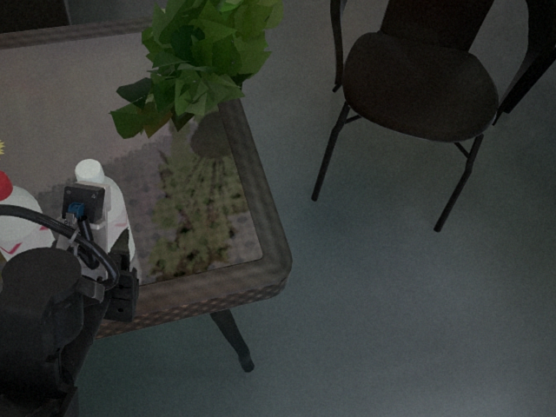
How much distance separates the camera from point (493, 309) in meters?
1.676

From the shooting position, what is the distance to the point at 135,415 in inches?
56.58

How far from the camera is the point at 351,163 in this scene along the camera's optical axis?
189.4 centimetres

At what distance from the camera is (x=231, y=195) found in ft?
3.299

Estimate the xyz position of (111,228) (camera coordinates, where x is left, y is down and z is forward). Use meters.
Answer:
(0.226, 0.027, 0.803)

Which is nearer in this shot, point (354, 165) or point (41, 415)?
point (41, 415)

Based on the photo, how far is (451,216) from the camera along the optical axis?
1825mm

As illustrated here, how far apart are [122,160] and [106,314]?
1.592ft

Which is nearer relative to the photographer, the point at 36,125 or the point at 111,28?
the point at 36,125

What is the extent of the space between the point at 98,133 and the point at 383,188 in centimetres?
104.2

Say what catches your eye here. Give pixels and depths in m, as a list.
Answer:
- potted plant [190, 51]: 0.816 m

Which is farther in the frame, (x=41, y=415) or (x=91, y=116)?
(x=91, y=116)

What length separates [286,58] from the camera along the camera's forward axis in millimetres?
2107

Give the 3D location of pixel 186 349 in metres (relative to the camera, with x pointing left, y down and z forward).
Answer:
(0.238, 0.367, 1.533)

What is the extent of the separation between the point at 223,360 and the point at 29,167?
2.489 ft

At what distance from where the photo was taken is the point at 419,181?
1.884 m

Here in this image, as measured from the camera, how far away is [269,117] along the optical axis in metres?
1.960

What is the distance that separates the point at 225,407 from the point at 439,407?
548 mm
